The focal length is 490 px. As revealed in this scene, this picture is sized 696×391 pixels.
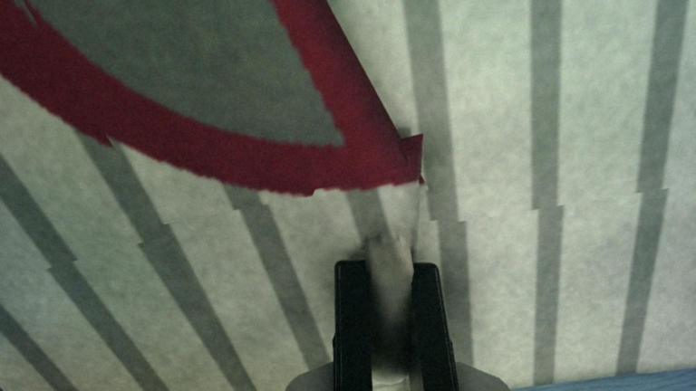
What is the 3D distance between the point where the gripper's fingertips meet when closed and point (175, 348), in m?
0.065

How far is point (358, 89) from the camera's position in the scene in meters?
0.102

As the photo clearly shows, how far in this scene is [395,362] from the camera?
11.3cm

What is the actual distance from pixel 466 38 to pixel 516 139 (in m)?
0.028

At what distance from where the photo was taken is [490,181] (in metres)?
0.121

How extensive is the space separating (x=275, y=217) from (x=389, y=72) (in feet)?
0.143

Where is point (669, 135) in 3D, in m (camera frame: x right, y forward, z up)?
(0.077, 0.116, 0.014)

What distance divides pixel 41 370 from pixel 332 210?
4.07 inches

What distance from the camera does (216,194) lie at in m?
0.116

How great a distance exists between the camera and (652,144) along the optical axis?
117mm

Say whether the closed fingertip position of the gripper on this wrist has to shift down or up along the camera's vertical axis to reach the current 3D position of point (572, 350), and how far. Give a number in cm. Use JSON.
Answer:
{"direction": "down", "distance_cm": 2.4}

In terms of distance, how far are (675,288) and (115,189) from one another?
0.502 feet

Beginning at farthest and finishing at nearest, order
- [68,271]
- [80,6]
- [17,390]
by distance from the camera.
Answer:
[17,390]
[68,271]
[80,6]

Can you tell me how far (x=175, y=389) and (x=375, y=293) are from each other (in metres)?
0.079

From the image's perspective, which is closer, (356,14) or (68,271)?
(356,14)

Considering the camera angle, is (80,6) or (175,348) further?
(175,348)

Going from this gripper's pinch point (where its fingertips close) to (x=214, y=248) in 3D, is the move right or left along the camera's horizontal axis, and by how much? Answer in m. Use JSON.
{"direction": "left", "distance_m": 0.044}

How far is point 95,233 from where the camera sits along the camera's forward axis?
121mm

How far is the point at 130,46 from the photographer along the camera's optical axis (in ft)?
0.325

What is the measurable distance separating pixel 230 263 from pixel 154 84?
1.91 inches

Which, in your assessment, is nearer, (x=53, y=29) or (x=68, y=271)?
(x=53, y=29)

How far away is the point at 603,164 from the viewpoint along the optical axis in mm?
120

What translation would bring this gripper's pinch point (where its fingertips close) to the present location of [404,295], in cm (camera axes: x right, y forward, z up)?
(0.3, -1.6, 0.1)

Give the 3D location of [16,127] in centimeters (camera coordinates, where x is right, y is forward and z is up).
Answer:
(-7.3, 10.8, 1.5)

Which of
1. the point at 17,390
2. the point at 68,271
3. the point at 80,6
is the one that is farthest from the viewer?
the point at 17,390

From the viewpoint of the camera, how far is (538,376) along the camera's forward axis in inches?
6.14

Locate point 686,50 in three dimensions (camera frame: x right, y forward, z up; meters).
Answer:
(0.074, 0.107, 0.032)
